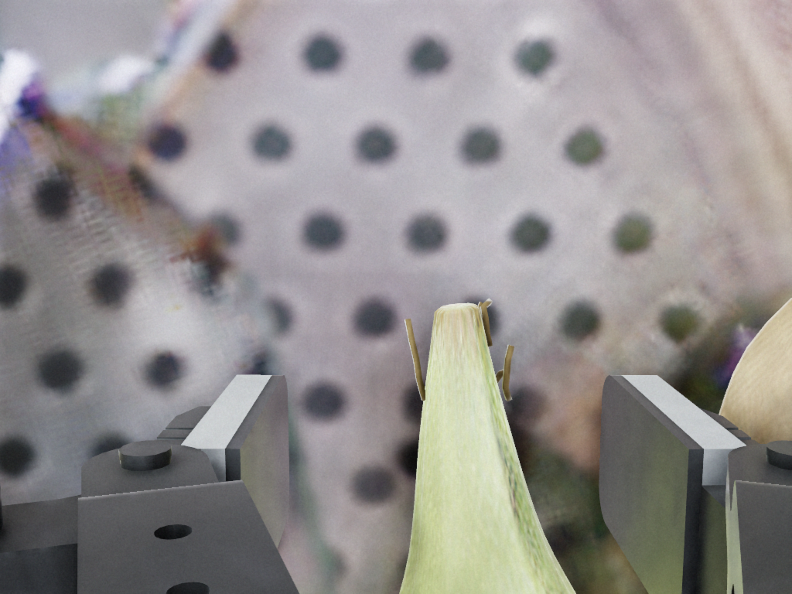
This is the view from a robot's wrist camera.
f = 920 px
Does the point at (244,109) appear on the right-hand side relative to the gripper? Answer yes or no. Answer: no
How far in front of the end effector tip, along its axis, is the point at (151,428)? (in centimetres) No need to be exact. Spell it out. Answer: two centimetres
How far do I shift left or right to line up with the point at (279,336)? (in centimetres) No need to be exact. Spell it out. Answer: three centimetres to the left
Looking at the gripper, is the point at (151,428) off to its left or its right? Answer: left
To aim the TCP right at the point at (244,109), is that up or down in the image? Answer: up
